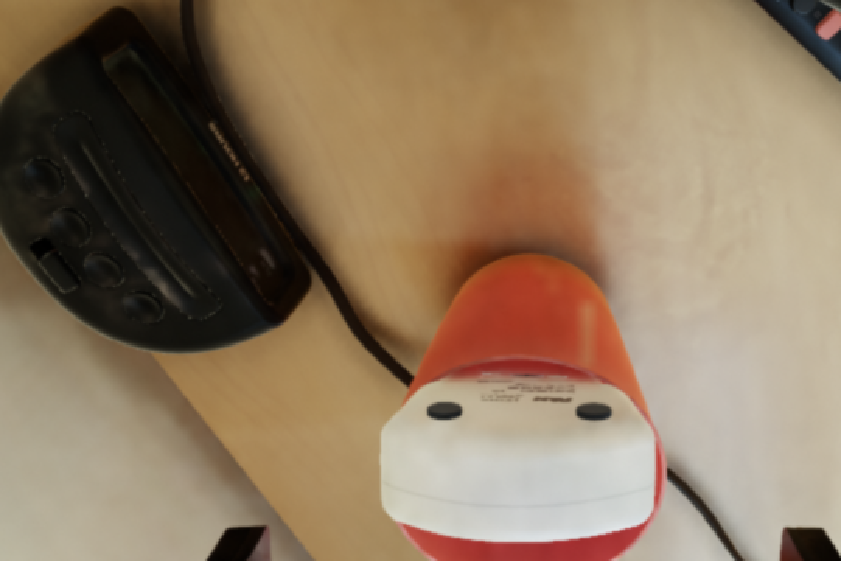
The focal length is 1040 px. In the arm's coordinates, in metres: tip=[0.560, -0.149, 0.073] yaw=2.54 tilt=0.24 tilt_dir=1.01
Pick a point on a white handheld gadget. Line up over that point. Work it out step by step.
White handheld gadget: pixel (580, 482)
Where the gripper would land: (528, 205)
Offset right in the image ≈ 0.012 m
Offset up in the image ≈ -0.012 m
Image right, in the arm's axes = (cos(yaw), sin(yaw)) = (cos(2.54), sin(2.54)) = (-0.824, 0.566)
Image up, in the arm's axes = (-sin(yaw), cos(yaw)) = (-0.566, -0.824)
Move = offset right × image right + offset up × image up = 0.012 × (-0.824, 0.566) + (-0.012) × (-0.566, -0.824) = (-0.003, 0.017) m
Target = tip + move = (0.560, -0.149) + (-0.003, 0.017) = (0.557, -0.132) m
Distance to move = √((-0.003)² + 0.017²) = 0.017 m
Lined up before moving (within 0.02 m)? 0.017 < 0.02, so yes
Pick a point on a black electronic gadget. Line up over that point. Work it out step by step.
Black electronic gadget: pixel (134, 202)
Where the gripper would land: (528, 205)
Offset right in the image ≈ -0.107 m
Offset up in the image ≈ 0.019 m
Image right, in the arm's axes = (cos(yaw), sin(yaw)) = (cos(2.54), sin(2.54)) = (-0.824, 0.566)
Image up, in the arm's axes = (-sin(yaw), cos(yaw)) = (-0.566, -0.824)
Move = offset right × image right + offset up × image up = -0.107 × (-0.824, 0.566) + 0.019 × (-0.566, -0.824) = (0.077, -0.076) m
Target = tip + move = (0.560, -0.149) + (0.077, -0.076) = (0.637, -0.225) m
Distance to move = √(0.077² + (-0.076)²) = 0.108 m
Lined up before moving (within 0.02 m)? 0.108 ≥ 0.02, so no
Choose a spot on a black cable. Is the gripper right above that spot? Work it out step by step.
Black cable: pixel (185, 20)
Where the gripper would land: (528, 205)
Offset right in the image ≈ -0.097 m
Offset up in the image ≈ 0.061 m
Image right, in the arm's axes = (cos(yaw), sin(yaw)) = (cos(2.54), sin(2.54)) = (-0.824, 0.566)
Image up, in the arm's axes = (-sin(yaw), cos(yaw)) = (-0.566, -0.824)
Move = offset right × image right + offset up × image up = -0.097 × (-0.824, 0.566) + 0.061 × (-0.566, -0.824) = (0.045, -0.105) m
Target = tip + move = (0.560, -0.149) + (0.045, -0.105) = (0.605, -0.254) m
Distance to move = √(0.045² + (-0.105)²) = 0.114 m
Lined up (within 0.02 m)? 0.114 ≥ 0.02, so no
